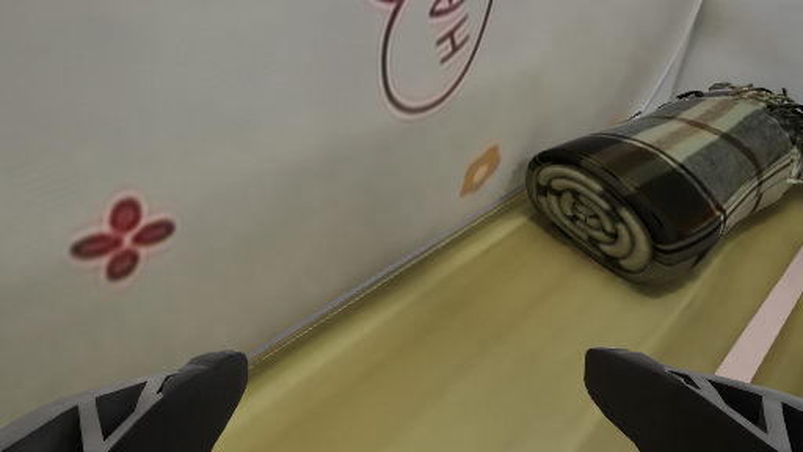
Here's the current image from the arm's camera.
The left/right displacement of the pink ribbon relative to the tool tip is 20.6 cm to the right.
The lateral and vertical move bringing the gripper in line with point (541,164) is 10.5 cm to the right and 3.1 cm up.
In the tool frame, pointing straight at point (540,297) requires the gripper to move down.
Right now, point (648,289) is 31.0 cm from the gripper tips.
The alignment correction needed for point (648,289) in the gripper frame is 17.3 cm to the right and 5.5 cm down.
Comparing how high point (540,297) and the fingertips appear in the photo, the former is higher.
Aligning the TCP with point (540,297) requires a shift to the right.
